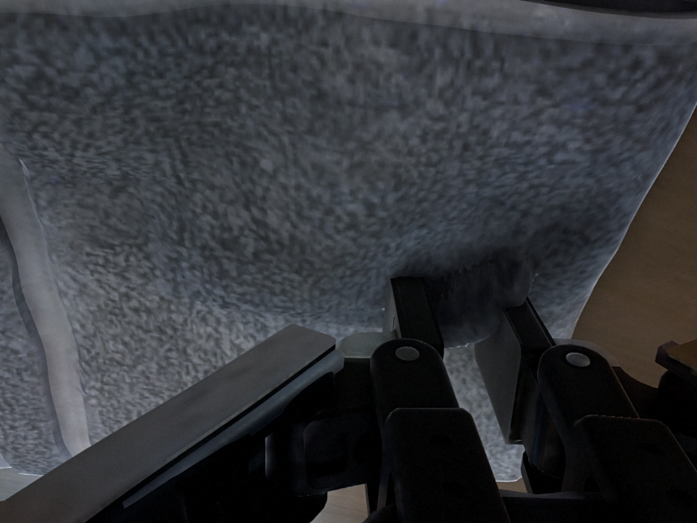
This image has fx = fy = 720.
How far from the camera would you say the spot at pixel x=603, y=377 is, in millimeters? Close to 119 millimeters.
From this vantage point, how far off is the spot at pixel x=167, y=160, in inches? It's about 5.4 inches away.
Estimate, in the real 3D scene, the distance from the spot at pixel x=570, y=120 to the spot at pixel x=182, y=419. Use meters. 0.078 meters or so.
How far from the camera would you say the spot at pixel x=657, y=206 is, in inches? I'd say 6.6 inches.
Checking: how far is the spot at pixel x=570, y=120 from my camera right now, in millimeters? 121 millimeters from the camera.
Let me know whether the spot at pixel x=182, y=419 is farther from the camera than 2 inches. Yes.
